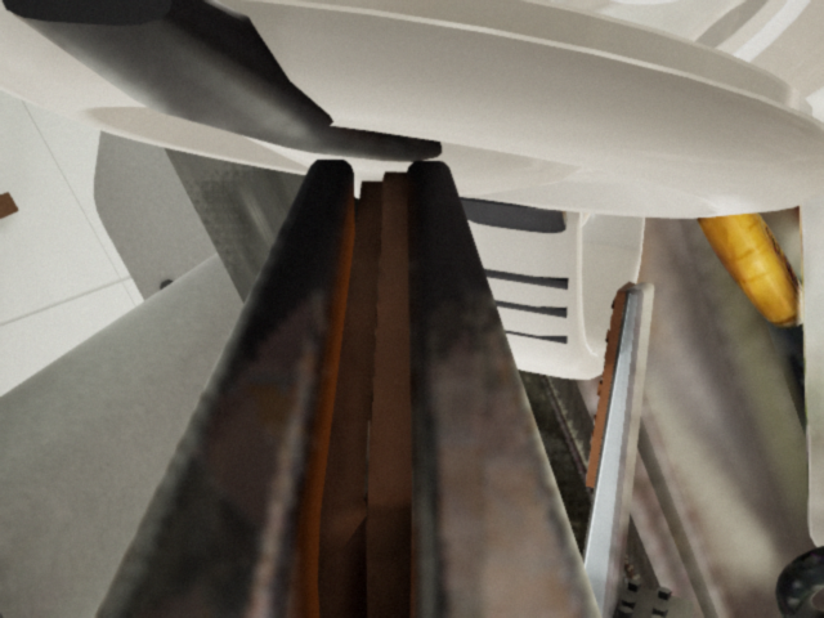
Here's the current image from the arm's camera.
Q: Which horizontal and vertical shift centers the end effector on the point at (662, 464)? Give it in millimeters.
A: 109 mm right; 183 mm down.
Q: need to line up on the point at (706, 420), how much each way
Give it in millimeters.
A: 149 mm right; 204 mm down.
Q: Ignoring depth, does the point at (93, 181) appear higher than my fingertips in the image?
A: Yes.
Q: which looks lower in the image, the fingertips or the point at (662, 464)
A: The point at (662, 464).
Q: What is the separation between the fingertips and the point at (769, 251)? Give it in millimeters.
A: 361 mm.
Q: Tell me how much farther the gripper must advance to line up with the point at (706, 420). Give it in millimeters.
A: 278 mm.
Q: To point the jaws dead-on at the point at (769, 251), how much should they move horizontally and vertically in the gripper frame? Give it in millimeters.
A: 171 mm right; 122 mm down.
